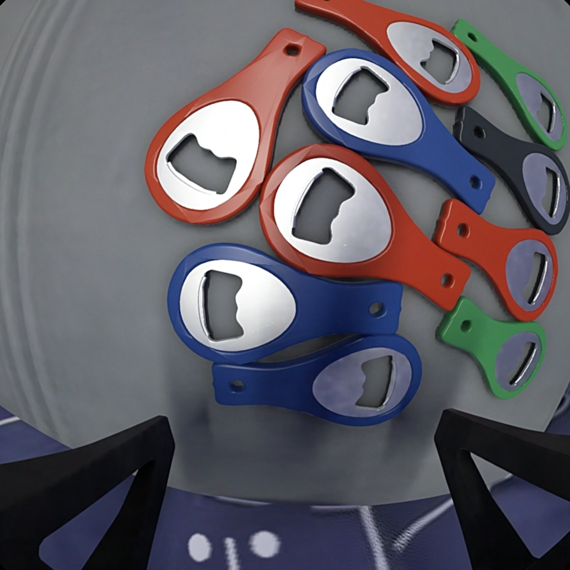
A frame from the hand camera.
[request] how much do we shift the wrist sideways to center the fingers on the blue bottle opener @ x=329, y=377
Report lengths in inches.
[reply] 0.4 right
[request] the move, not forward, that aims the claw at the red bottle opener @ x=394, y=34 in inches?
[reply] 1.6 right / 6.1 up
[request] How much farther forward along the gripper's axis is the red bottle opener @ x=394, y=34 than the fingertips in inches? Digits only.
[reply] 1.5
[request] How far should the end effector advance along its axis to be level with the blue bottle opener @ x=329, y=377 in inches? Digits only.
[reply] 1.4
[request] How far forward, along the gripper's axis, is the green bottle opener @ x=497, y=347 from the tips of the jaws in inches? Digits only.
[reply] 1.4
